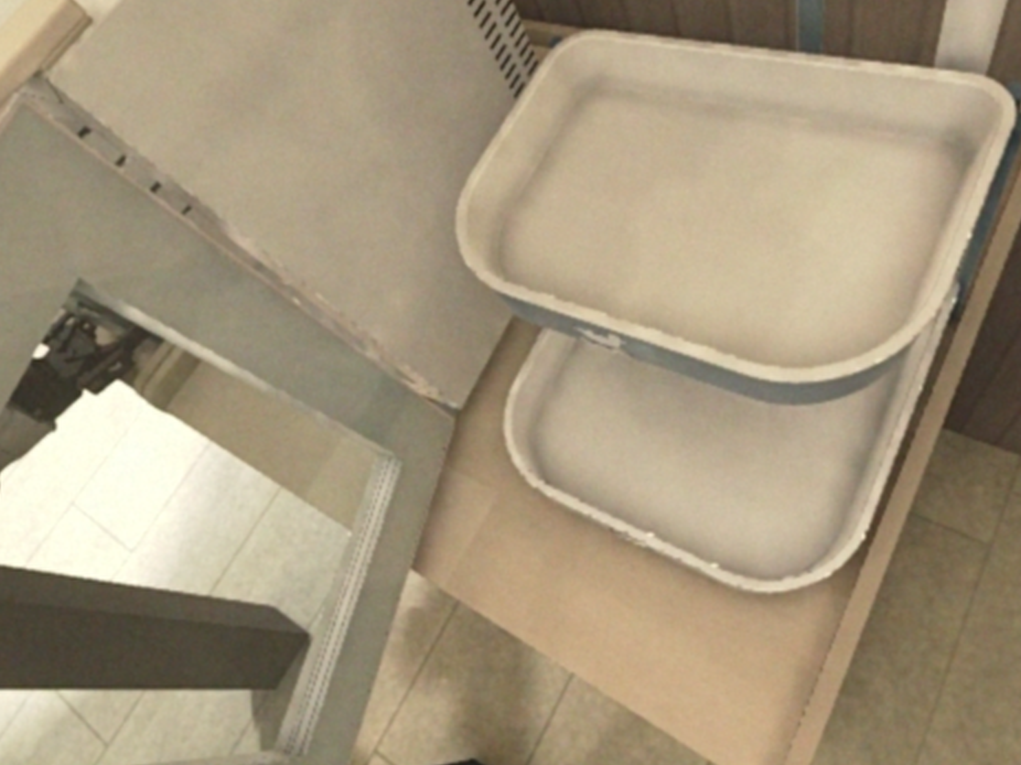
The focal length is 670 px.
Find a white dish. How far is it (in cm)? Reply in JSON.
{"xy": [589, 208], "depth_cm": 52.4}
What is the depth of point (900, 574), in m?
1.339
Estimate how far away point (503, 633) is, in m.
1.497
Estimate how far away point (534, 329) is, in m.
0.747
